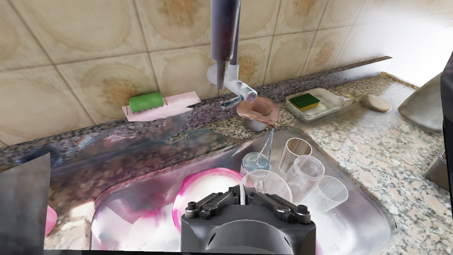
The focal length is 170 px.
<question>how much left or right till im lined up with the clear jar at (306, 178)
I need it in millimeters.</question>
<answer>148 mm to the right, more or less.</answer>
<question>How far is the clear jar at (306, 178) in front of your fingers, counting only the gripper's forward direction in millimeters?</question>
<answer>152 mm.</answer>
